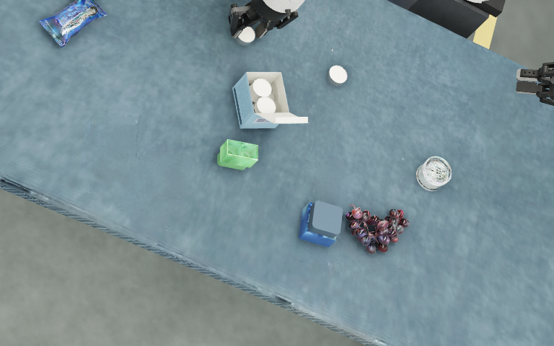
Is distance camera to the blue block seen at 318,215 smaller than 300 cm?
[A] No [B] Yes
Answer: A
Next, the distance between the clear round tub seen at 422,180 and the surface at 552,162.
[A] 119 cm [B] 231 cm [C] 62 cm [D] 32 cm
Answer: D
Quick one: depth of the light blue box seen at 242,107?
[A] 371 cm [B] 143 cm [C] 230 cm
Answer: A
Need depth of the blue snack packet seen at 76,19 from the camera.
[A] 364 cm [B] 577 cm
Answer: A
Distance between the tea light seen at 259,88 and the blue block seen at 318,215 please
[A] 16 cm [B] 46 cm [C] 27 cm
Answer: C
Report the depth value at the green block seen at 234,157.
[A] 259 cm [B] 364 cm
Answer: B
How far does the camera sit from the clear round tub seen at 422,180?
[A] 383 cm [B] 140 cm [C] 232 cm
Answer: A
